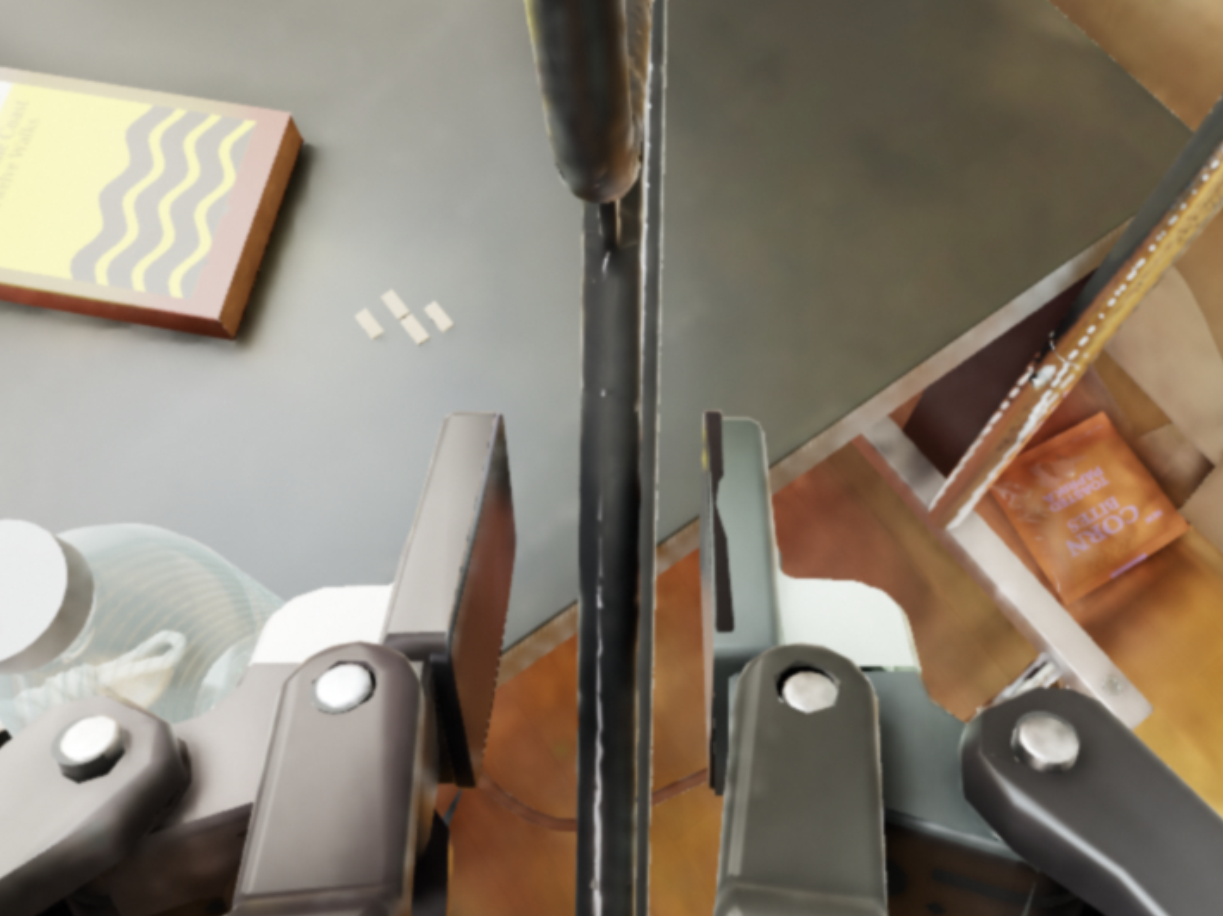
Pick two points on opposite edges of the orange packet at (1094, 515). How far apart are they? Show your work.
Real size: about 11.6 cm
Opposite edges: (1045, 440), (1129, 568)
Size in the image = sqrt((1129 - 1045)^2 + (568 - 440)^2) = 153 px
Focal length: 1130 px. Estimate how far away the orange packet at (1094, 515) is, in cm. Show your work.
Depth = focal length * real size / size in the image = 1130 * 11.6 / 153 = 85.7 cm
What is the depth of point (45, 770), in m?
0.09
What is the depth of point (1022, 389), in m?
0.58
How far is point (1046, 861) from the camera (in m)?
0.08
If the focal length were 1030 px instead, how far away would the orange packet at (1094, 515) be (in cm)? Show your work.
Depth = focal length * real size / size in the image = 1030 * 11.6 / 153 = 78.1 cm
